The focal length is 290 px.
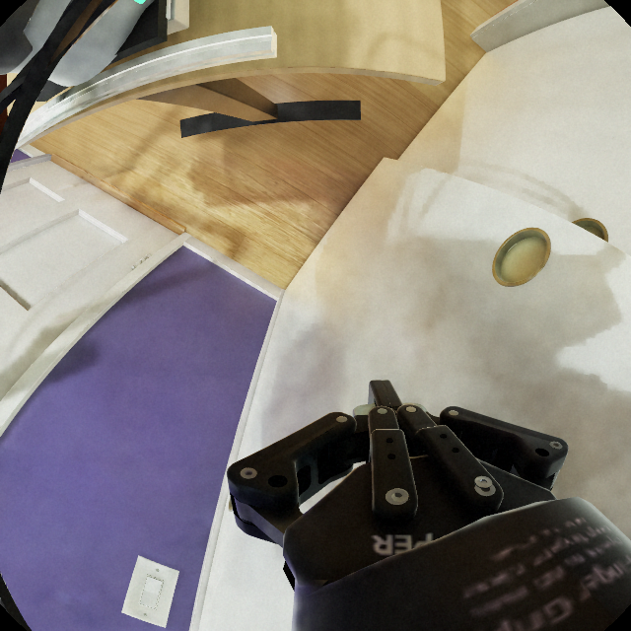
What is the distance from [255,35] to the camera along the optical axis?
163 mm

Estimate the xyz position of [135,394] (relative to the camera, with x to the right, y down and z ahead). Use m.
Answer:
(-0.412, 0.182, 0.572)

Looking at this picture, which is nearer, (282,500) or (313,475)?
(282,500)

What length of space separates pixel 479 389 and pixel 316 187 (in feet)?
3.315

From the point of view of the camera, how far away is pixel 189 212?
3.610 feet

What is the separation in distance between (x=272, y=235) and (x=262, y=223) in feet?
0.206

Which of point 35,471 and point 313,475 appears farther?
point 35,471

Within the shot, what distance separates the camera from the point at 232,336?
2.976 ft

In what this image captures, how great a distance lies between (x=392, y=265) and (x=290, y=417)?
0.947ft

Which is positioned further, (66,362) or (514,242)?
(66,362)

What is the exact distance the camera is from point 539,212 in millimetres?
194

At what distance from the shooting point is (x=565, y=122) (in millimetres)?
236

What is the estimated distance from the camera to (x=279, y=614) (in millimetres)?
187

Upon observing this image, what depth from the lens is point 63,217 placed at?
2.533ft

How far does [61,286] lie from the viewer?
60.9 centimetres

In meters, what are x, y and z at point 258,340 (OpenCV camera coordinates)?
(-0.189, 0.084, 0.968)

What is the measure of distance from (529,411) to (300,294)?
0.818 meters
